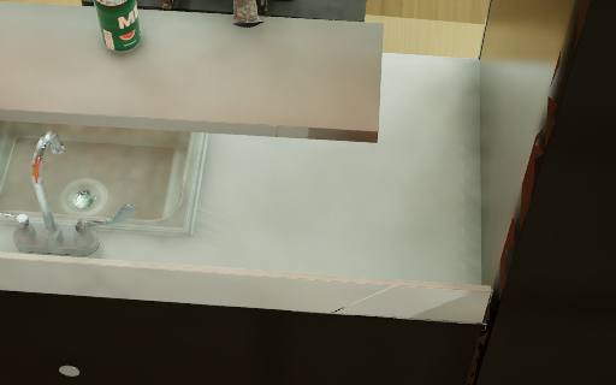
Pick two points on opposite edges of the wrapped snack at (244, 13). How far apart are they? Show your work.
Real size ≈ 3.4 cm
Opposite edges: (233, 13), (257, 13)
Size in the image = 257 − 233 = 24 px
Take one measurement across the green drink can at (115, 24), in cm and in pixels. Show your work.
Real size ≈ 5.6 cm
Opposite edges: (100, 27), (139, 20)
Size in the image = √((139 − 100)² + (27 − 20)²) = 40 px
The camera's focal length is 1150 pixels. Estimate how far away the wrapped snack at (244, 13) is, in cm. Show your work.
Depth = focal length × real size ÷ size in the image = 1150 × 3.4 ÷ 24 = 162.9 cm
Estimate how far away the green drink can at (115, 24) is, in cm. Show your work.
Depth = focal length × real size ÷ size in the image = 1150 × 5.6 ÷ 40 = 161.0 cm
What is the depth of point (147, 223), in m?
2.076
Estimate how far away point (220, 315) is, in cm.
200.7
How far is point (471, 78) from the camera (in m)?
2.294
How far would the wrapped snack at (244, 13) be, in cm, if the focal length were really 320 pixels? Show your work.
Depth = focal length × real size ÷ size in the image = 320 × 3.4 ÷ 24 = 45.3 cm
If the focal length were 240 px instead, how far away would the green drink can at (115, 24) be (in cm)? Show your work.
Depth = focal length × real size ÷ size in the image = 240 × 5.6 ÷ 40 = 33.6 cm
